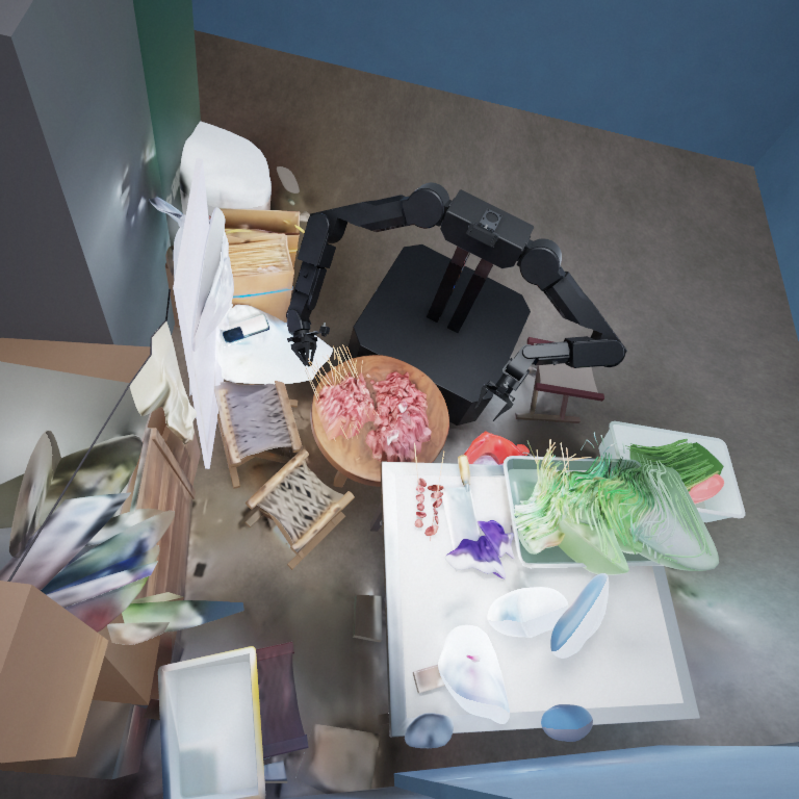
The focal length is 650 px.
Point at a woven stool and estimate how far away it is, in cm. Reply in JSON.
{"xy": [295, 493], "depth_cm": 217.1}
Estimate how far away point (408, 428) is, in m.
2.199
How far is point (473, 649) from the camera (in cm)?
173.9
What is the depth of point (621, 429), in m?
2.380
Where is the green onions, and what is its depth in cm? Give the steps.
Pixel: (654, 532)
Opposite edges: (521, 504), (698, 512)
Span in the image = sqrt((698 - 521)^2 + (512 - 504)^2) = 177 px
Real span ≈ 54.0 cm
Depth = focal length * real span / span in the image = 650 * 54.0 / 177 = 198.3 cm
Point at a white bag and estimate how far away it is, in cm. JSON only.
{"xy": [484, 691], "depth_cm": 166.6}
